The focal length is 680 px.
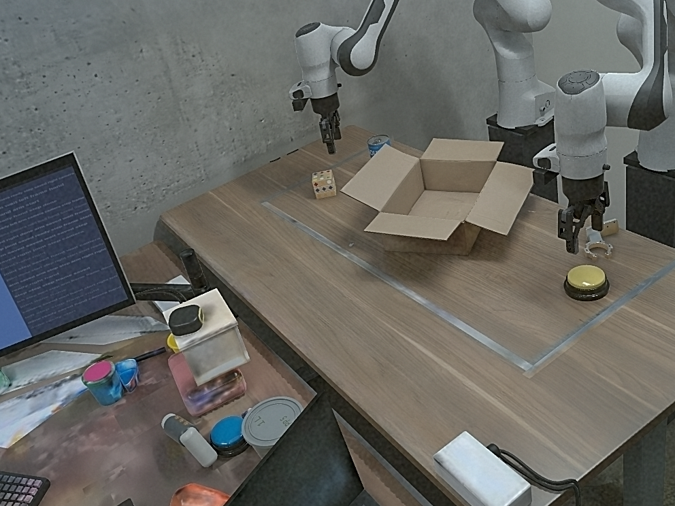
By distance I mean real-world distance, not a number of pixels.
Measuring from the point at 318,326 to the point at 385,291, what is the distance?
17.1cm

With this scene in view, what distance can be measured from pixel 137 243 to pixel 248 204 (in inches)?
15.00

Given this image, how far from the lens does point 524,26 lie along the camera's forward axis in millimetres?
1827

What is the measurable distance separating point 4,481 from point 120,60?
43.95 inches

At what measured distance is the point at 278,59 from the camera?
2.134 meters

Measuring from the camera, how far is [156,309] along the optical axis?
1.806 m

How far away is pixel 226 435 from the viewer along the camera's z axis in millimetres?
1314

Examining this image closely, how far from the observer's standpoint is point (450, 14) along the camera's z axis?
242.4 cm

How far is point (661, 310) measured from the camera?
127.1cm

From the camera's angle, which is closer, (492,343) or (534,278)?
(492,343)

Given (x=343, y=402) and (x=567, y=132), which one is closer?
(x=567, y=132)

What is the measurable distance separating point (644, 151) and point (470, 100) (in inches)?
40.57

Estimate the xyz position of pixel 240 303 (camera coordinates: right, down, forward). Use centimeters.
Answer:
(-33.9, 17.7, 238.9)

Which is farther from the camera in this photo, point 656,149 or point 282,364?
point 656,149

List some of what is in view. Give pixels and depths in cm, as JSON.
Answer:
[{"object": "keyboard", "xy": [7, 490], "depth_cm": 134.3}, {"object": "blue tub", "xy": [94, 379], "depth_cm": 148.5}, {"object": "wooden box", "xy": [222, 345], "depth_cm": 140.0}, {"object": "yellow button", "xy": [581, 278], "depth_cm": 134.2}, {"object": "brown cardboard box", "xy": [458, 195], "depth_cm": 177.7}, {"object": "white box", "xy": [487, 479], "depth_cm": 99.9}]

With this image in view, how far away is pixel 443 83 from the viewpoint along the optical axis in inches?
99.27

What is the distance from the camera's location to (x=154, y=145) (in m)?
2.022

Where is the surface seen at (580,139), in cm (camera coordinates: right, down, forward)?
(42.4, -19.9, 117.5)
